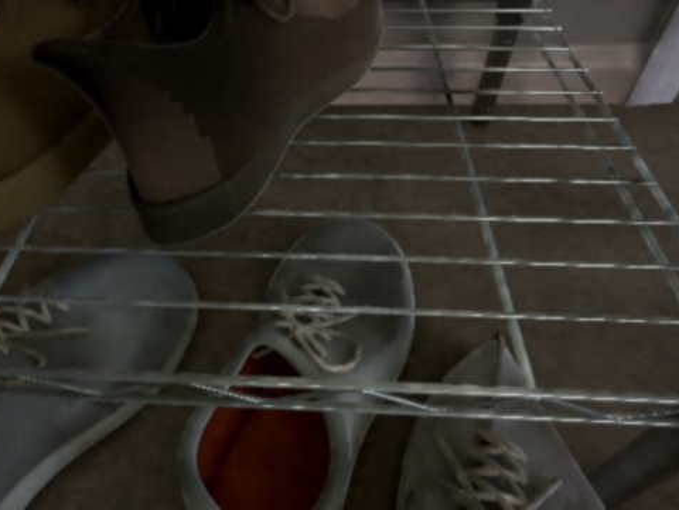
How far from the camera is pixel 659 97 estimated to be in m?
0.604

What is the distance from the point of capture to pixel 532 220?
26.3 centimetres

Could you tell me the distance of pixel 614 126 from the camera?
32.0cm

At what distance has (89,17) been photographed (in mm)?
260

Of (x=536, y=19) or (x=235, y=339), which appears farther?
(x=536, y=19)

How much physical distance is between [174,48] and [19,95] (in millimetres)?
90

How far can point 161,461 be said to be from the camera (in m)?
0.316

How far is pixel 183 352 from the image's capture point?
0.359m

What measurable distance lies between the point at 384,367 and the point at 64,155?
0.725 ft

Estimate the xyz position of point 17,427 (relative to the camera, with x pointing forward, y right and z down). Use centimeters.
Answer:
(26.4, -18.0, 9.6)

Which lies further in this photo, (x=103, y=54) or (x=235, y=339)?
(x=235, y=339)

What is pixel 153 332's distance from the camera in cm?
32.6

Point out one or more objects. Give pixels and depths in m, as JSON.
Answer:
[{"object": "brown shoe", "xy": [200, 163], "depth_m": 0.217}]

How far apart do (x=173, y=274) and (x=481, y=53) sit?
16.29 inches

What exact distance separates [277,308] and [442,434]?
0.408ft

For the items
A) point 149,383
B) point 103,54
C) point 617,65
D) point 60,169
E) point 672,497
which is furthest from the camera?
point 617,65

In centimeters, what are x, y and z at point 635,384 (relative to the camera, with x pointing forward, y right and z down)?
(37.2, 20.9, 9.2)

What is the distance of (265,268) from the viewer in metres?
0.425
